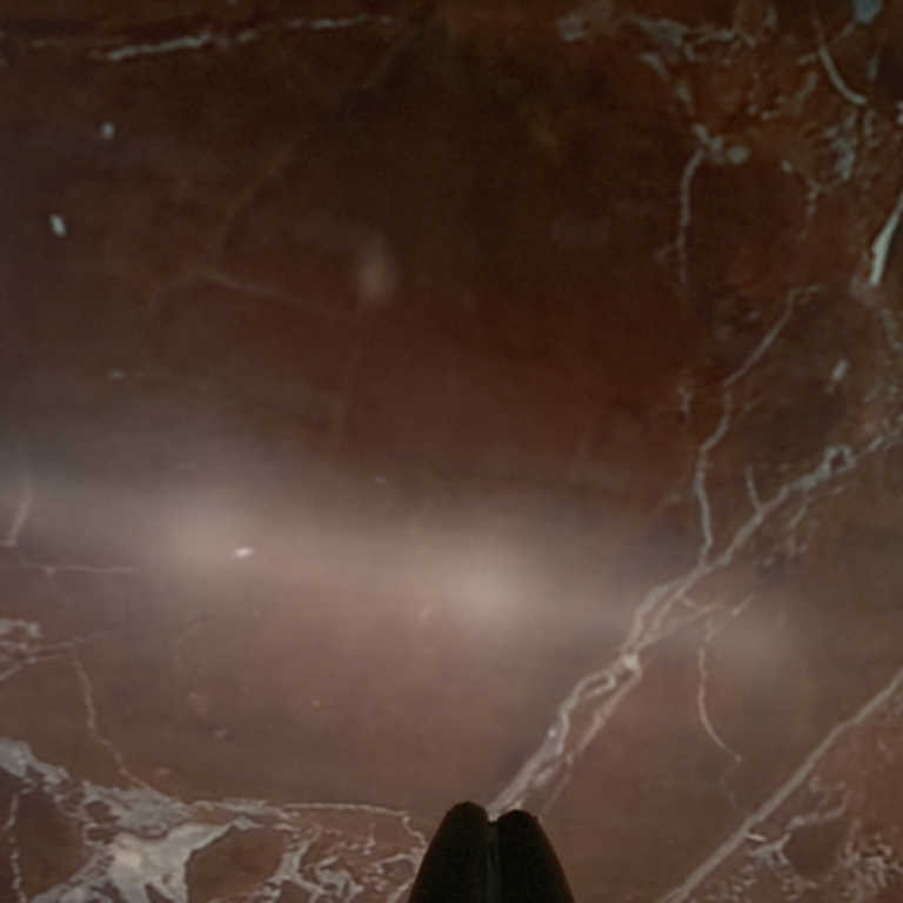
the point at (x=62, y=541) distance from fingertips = 3 in
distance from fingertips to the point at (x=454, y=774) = 3 in
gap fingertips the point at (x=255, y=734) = 3 in
